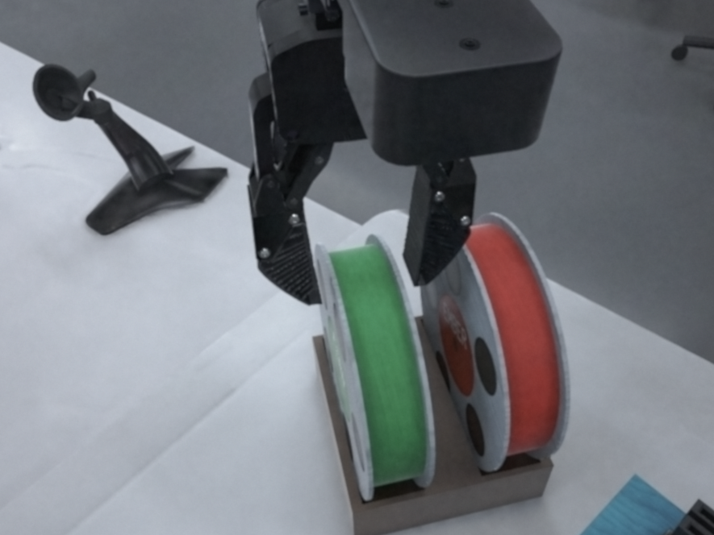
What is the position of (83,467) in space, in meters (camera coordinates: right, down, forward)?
(-0.209, 0.153, 0.497)

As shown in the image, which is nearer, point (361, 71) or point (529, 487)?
point (361, 71)

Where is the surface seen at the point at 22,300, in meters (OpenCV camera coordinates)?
(-0.351, 0.034, 0.682)

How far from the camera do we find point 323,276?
0.43m

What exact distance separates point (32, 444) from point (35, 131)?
1.705 ft

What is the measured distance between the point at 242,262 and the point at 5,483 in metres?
0.30

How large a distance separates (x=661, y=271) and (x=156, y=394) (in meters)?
1.48

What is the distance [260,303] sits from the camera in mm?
670

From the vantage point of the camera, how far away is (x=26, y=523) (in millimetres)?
468

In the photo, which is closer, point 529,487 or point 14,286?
point 529,487

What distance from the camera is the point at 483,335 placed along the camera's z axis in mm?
380

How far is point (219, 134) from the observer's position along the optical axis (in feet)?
7.17

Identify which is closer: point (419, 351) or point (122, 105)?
point (419, 351)

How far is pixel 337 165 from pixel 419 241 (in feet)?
5.63

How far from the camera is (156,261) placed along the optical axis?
0.72 m

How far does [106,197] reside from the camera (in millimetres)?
779

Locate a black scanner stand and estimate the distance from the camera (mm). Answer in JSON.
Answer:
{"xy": [55, 89], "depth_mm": 697}

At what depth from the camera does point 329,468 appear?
0.49 metres
